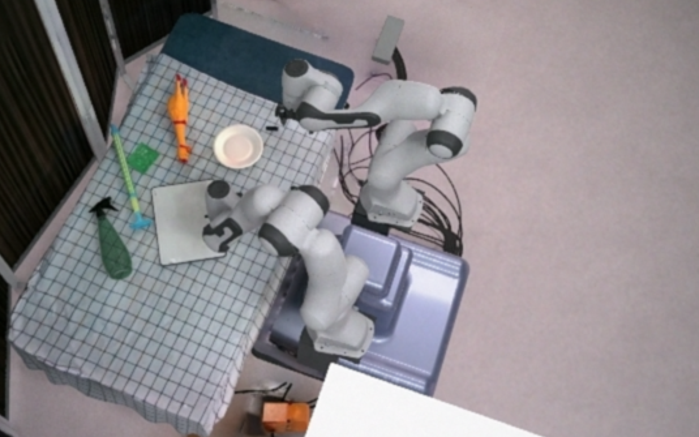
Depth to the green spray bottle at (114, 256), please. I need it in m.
That's 2.74m.
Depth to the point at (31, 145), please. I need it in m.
It's roughly 3.14m from the lens.
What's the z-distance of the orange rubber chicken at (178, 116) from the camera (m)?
Roughly 3.01m from the viewpoint.
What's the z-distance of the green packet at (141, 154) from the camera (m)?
The green packet at (141, 154) sits about 2.99m away.
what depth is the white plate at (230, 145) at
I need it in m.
Around 3.04m.
